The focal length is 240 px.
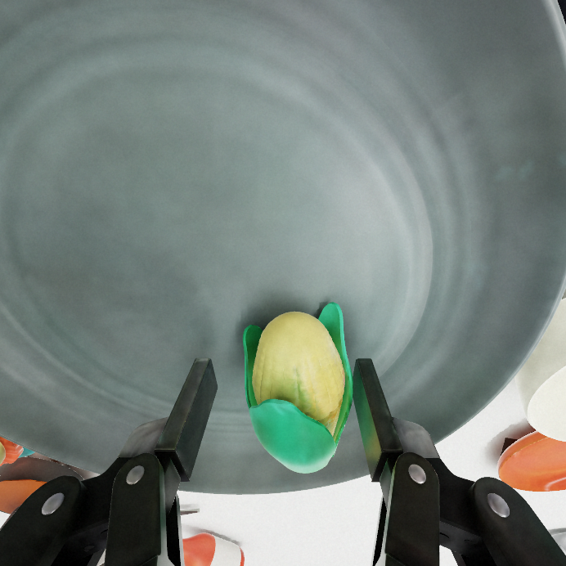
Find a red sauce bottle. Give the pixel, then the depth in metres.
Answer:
(203,549), 0.285 metres

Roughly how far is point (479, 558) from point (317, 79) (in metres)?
0.14

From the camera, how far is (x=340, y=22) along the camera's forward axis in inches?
2.29

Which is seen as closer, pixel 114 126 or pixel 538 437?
pixel 114 126

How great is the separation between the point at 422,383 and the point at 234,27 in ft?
0.52

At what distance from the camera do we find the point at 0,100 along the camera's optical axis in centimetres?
7.7

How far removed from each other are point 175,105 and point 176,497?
0.413ft

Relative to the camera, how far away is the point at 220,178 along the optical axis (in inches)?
3.39

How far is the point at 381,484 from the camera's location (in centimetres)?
8.1

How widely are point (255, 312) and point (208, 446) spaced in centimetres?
11.1

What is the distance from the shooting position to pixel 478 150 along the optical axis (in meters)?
0.07

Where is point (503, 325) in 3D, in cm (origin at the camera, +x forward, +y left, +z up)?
(8.9, -8.5, -1.6)

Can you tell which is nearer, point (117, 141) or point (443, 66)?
point (443, 66)

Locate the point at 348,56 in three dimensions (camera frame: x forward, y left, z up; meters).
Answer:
(0.063, -0.018, 0.063)

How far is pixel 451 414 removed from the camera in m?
0.11

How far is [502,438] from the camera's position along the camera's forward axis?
0.18m

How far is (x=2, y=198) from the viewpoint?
0.10 meters

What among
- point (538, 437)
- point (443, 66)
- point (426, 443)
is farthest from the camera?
point (538, 437)
